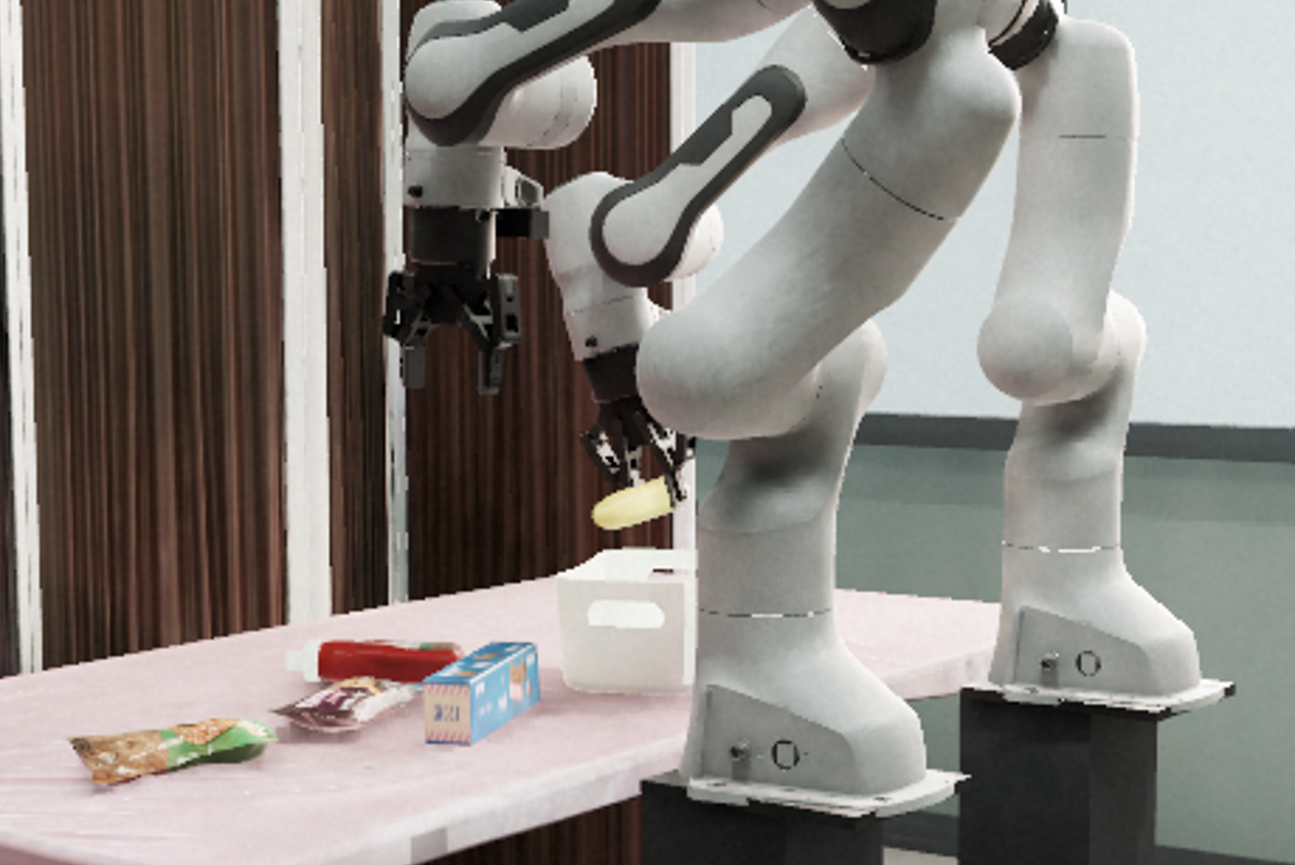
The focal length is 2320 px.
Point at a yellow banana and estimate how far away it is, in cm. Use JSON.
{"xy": [654, 497], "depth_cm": 235.8}
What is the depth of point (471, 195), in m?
2.00
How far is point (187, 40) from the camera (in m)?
2.65
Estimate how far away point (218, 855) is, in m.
1.67
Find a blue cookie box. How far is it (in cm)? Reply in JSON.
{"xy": [496, 677], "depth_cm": 209.1}
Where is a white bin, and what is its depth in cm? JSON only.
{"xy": [629, 621], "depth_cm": 246.4}
